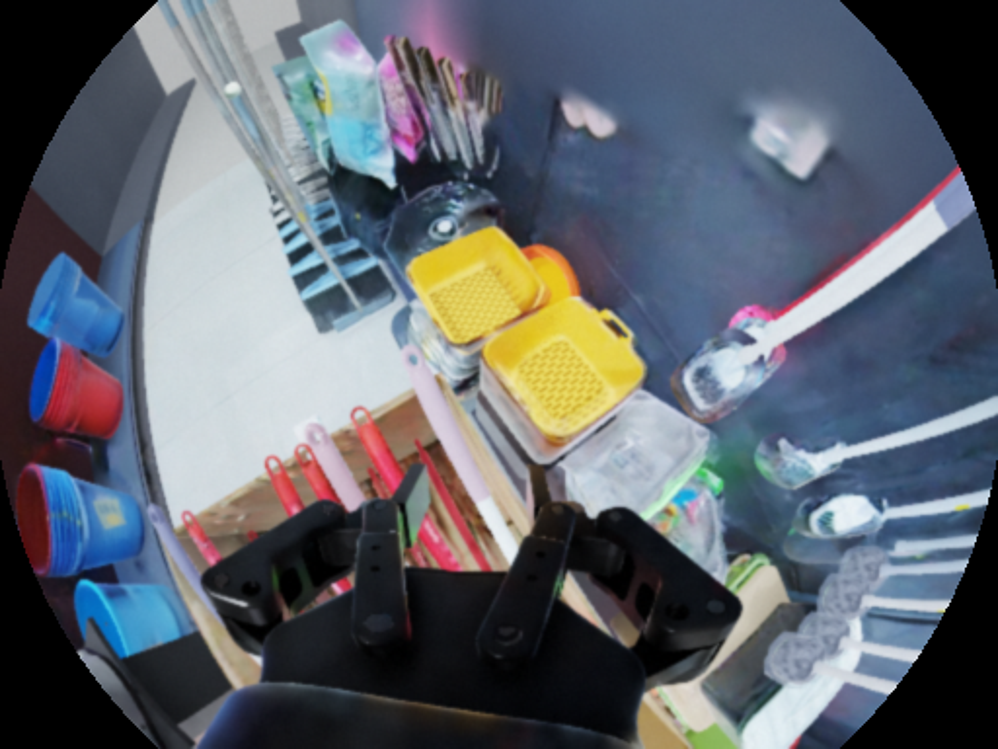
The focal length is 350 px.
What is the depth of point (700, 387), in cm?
35.6
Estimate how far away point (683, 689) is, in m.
0.423
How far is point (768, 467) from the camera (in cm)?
39.7
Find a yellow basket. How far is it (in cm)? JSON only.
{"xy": [577, 377], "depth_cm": 60.7}
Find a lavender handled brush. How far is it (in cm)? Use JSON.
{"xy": [156, 521], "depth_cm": 22.2}
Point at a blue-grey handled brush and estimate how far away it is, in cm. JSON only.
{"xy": [722, 385], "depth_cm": 33.2}
